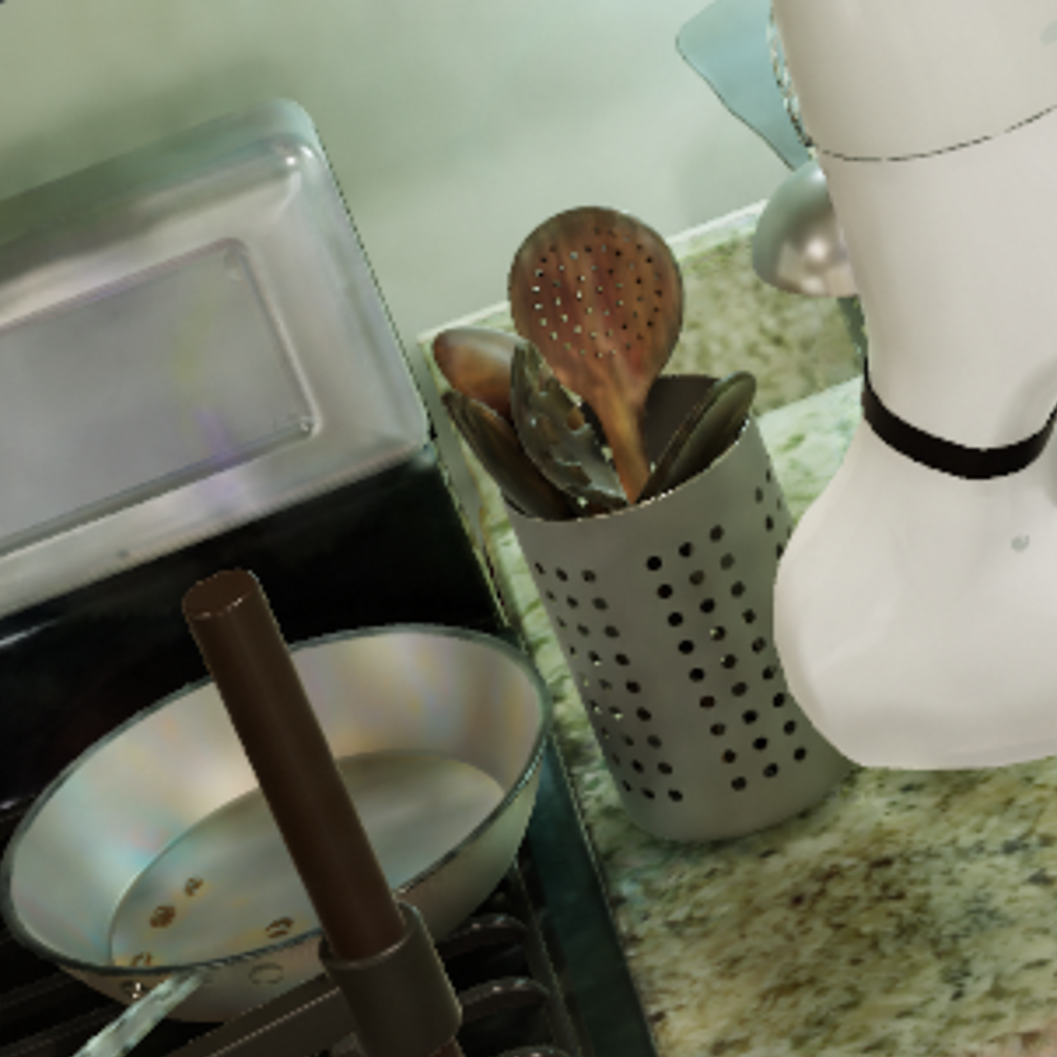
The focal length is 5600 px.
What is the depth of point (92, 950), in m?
2.569
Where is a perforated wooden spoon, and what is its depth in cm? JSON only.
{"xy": [652, 330], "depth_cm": 253.3}
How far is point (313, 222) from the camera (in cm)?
264.4
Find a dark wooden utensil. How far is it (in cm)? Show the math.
Pixel: (495, 442)
Edges: (455, 392), (550, 517)
Span in the image = √((550 - 455)² + (517 - 392)²) = 157 px
Actual span ≈ 7.0 cm
Distance = focal length × actual span / span in the image = 5600 × 7.0 / 157 = 249.7 cm
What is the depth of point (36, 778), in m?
2.755
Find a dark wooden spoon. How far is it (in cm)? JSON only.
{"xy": [726, 414], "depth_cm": 247.0}
